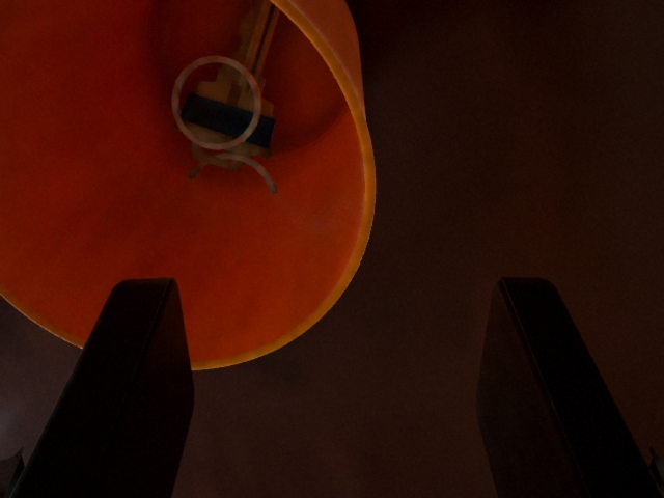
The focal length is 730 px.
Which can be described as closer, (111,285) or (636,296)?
(111,285)

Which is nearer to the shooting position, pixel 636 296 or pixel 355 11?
pixel 355 11

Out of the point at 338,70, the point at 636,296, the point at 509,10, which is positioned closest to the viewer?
the point at 338,70

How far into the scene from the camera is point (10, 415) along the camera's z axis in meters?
0.273

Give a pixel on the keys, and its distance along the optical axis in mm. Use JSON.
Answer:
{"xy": [243, 110], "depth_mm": 180}

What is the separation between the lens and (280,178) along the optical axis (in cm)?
18.8

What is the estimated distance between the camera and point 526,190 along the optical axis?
0.202 metres

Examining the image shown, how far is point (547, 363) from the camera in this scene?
68 millimetres

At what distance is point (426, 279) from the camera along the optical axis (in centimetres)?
22.0

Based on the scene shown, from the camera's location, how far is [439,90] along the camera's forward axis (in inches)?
7.51

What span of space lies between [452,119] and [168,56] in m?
0.078

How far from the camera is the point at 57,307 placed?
0.462 feet

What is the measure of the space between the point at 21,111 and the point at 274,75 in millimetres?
69

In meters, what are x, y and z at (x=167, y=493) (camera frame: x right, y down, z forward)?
(-0.018, 0.027, 0.079)

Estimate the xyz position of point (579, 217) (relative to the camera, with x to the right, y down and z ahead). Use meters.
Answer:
(0.069, -0.009, 0.204)

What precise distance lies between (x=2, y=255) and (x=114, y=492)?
9.0cm

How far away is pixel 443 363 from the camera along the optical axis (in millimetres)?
235

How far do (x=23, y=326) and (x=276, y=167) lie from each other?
0.387 ft
